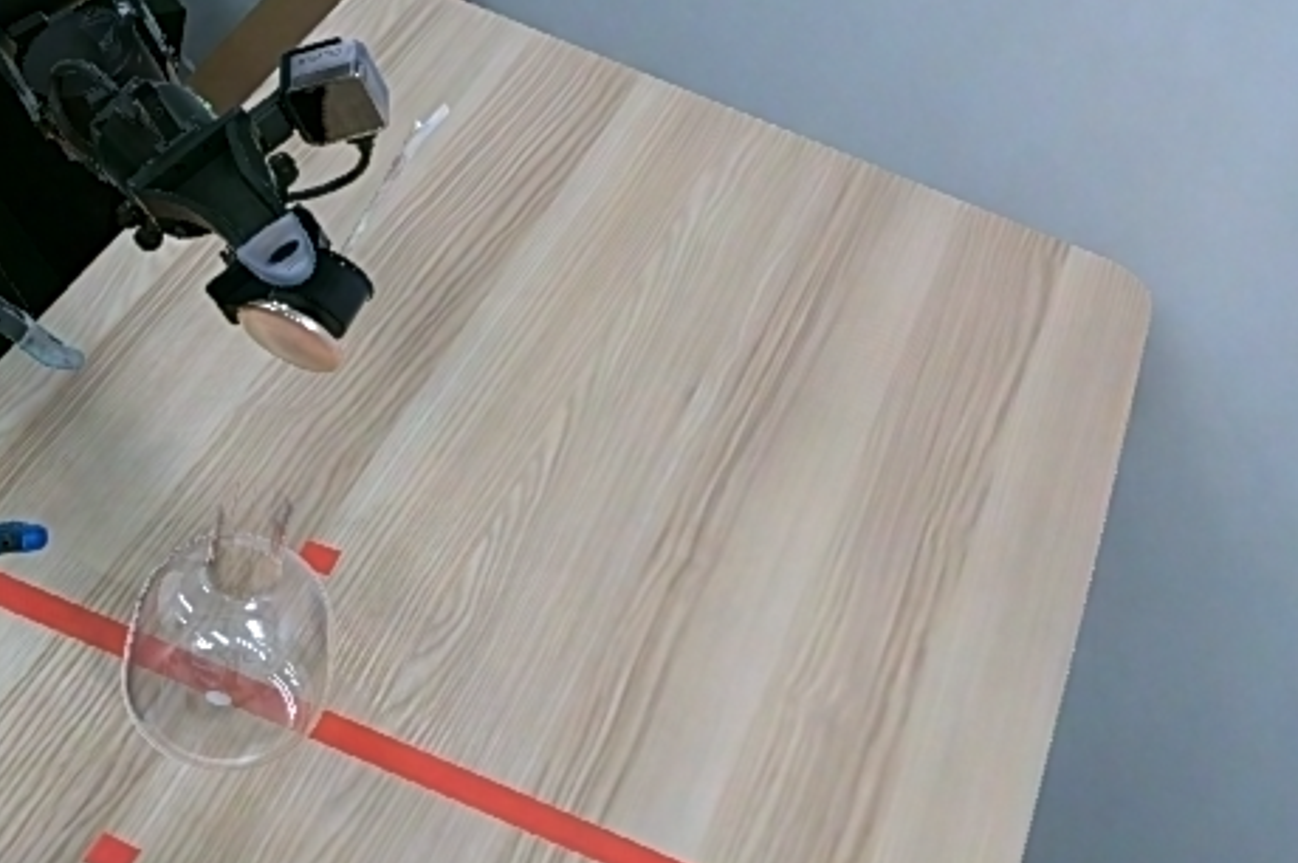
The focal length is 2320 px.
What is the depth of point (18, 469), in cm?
119.3
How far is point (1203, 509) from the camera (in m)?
1.637
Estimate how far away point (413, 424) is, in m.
1.302
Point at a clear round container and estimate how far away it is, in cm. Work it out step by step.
Position in the image: (232, 650)
Opposite edges: (202, 769), (273, 485)
Apparent size = √((273 − 202)² + (769 − 485)²) = 293 px
Real size ≈ 13.8 cm
Depth = focal length × real size ÷ apparent size = 2320 × 13.8 ÷ 293 = 109.3 cm
